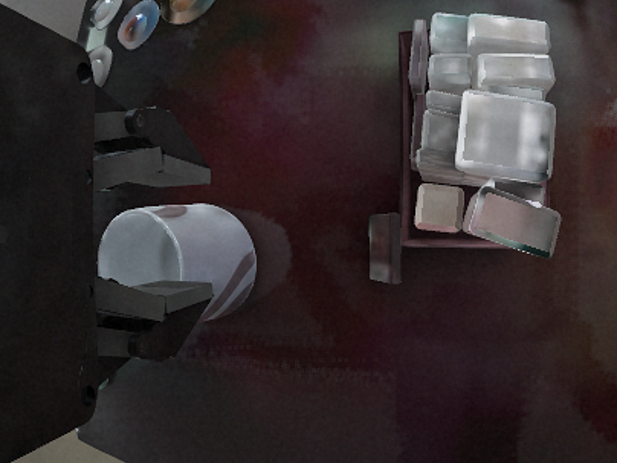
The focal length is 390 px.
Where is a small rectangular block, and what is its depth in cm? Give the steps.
Pixel: (388, 257)
Edges: (384, 213), (384, 282)
Apparent size = 282 − 213 = 69 px
Real size ≈ 4.5 cm
Distance = focal length × real size / apparent size = 390 × 4.5 / 69 = 25.4 cm
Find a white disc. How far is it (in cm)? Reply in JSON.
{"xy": [100, 14], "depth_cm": 37.4}
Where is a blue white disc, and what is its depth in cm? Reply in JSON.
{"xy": [132, 31], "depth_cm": 35.6}
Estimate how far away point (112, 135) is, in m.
0.10
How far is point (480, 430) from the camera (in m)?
0.26
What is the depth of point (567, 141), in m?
0.26
